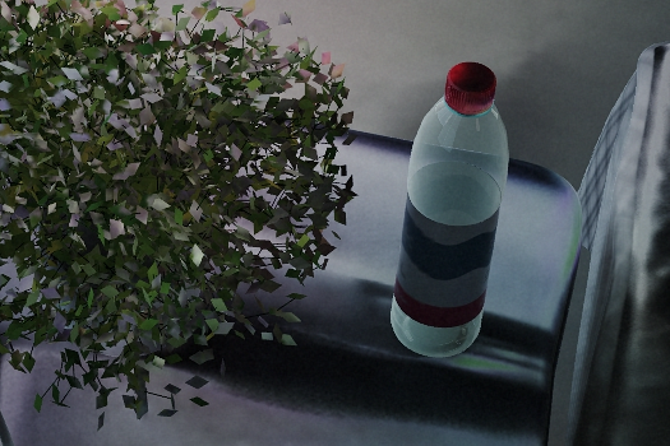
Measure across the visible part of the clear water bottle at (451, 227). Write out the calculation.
Physical size ≈ 6.1 cm
Edge pixels: (403, 222), (496, 233)
Apparent size = √((496 - 403)² + (233 - 222)²) = 94 px
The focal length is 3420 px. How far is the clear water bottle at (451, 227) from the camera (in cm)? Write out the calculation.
Depth = focal length · physical size / apparent size = 3420 · 6.1 / 94 = 221.9 cm
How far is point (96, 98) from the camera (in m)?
2.10
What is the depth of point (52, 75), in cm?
213.4
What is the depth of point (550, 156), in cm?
348.9
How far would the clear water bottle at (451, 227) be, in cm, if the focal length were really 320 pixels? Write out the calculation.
Depth = focal length · physical size / apparent size = 320 · 6.1 / 94 = 20.8 cm
